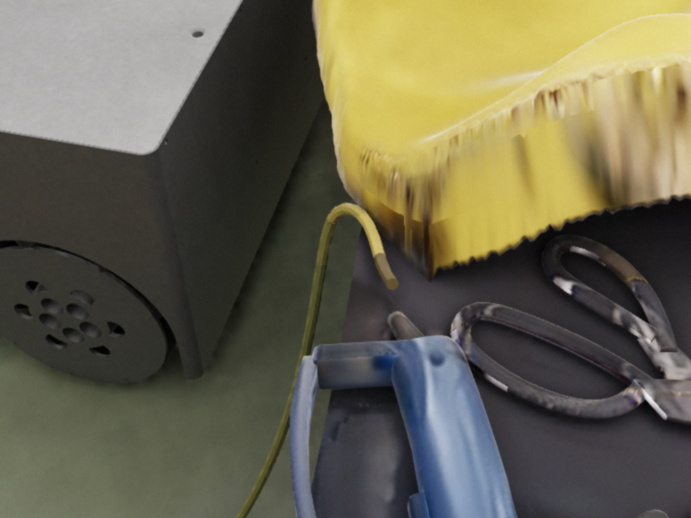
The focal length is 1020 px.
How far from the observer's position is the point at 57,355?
3.081 feet

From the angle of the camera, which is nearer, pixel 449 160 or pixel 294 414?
pixel 294 414

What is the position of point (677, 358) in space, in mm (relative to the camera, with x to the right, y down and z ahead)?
(178, 54, 544)

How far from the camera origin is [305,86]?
1.080m

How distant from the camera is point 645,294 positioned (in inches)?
22.41

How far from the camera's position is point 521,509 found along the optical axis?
1.610 feet

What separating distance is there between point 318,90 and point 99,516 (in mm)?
524

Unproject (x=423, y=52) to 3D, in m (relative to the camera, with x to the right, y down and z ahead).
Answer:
(0.051, -0.137, 0.676)

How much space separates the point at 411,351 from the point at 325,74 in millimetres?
255

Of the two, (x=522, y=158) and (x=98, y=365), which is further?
(x=98, y=365)

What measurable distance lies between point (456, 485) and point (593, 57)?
0.225 metres

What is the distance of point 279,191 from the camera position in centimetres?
105.3

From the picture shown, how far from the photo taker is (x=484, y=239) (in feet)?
1.855

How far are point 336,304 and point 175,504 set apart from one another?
0.262 metres

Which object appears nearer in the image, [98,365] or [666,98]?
[666,98]

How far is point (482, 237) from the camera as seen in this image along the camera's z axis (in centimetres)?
56.6

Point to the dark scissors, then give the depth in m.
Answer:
[682, 403], 0.519 m

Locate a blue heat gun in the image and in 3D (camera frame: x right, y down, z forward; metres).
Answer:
(425,371), at (0.040, 0.056, 0.506)

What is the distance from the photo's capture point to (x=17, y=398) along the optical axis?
955mm
